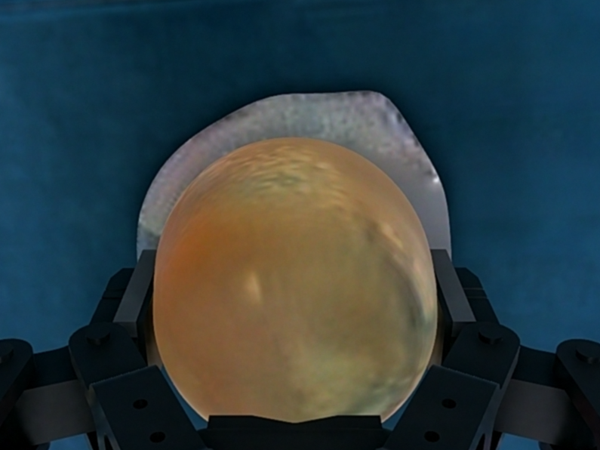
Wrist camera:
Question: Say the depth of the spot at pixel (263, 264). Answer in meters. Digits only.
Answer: 0.143

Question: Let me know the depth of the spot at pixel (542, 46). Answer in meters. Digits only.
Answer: 0.192

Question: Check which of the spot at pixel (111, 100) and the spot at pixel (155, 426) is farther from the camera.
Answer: spot at pixel (111, 100)

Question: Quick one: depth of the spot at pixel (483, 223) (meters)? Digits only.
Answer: 0.208

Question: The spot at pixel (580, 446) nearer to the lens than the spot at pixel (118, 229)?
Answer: yes

